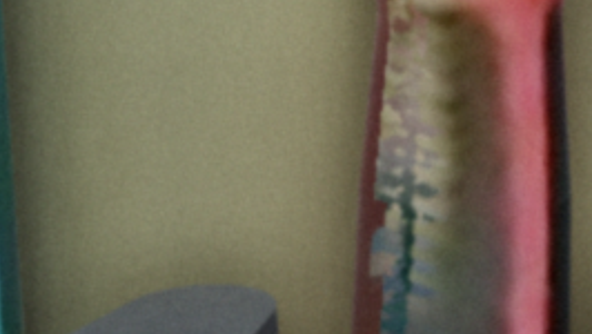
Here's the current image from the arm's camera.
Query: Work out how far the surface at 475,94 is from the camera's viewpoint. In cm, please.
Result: 16.9cm.
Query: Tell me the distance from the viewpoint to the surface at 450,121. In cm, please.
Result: 16.9cm.
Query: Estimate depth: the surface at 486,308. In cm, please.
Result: 17.1cm.
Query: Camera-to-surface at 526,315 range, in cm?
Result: 17.3cm.
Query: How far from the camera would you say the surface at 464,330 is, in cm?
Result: 17.1cm.
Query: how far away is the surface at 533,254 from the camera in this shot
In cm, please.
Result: 17.2cm.
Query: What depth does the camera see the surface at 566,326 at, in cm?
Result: 17.9cm.
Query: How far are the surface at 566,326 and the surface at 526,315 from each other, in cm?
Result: 0.9cm.
